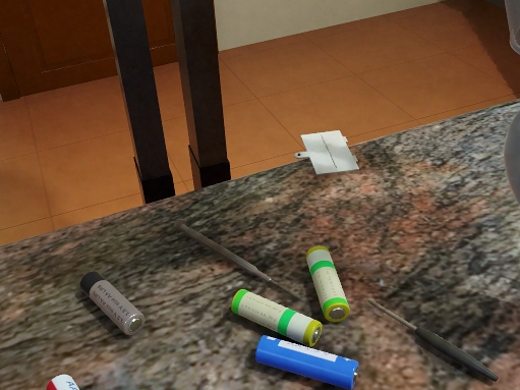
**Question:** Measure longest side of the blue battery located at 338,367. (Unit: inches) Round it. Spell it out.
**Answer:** two inches

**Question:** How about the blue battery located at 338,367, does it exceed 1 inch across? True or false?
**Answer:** false

